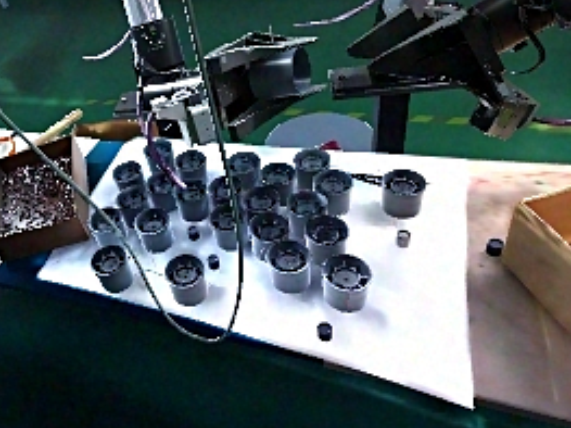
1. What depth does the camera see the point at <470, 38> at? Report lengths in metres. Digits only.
0.501
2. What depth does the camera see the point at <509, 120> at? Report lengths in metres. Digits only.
0.588
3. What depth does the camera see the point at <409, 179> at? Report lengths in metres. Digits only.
0.792
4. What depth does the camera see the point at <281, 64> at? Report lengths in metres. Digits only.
0.530
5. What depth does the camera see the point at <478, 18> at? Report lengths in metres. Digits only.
0.526
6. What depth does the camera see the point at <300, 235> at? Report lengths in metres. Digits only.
0.758
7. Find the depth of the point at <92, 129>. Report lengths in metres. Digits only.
1.537
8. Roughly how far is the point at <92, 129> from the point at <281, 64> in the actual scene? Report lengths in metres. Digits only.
1.215
